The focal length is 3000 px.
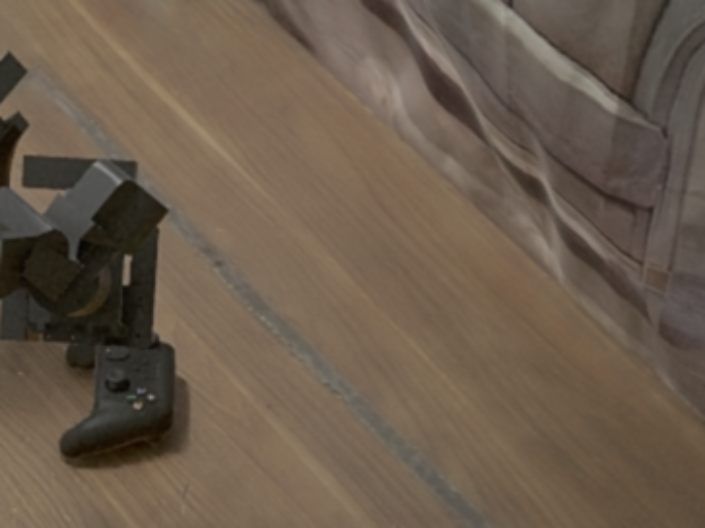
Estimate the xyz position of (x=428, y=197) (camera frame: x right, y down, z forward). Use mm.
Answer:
(76, -67, 2995)

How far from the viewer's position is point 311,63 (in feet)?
10.434

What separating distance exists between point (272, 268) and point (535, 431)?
1.092 feet

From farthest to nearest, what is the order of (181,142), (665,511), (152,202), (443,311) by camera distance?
(181,142) → (443,311) → (665,511) → (152,202)

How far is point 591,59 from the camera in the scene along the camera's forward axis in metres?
2.629

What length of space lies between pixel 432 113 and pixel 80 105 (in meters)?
0.374

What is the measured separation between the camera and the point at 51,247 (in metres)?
2.258

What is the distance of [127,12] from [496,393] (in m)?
0.732

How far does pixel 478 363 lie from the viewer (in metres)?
2.786

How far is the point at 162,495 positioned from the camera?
8.595 ft

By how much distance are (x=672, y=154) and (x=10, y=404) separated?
2.084ft

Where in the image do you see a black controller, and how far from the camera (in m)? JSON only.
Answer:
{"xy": [123, 406], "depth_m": 2.646}

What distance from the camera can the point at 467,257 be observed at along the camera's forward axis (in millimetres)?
2917

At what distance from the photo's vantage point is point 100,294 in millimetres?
2343

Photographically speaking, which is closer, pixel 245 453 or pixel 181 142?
pixel 245 453

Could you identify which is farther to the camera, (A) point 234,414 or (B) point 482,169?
(B) point 482,169

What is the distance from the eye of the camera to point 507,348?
2.807 metres

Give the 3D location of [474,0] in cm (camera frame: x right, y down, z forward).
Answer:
(11.2, -24.2, 275.5)
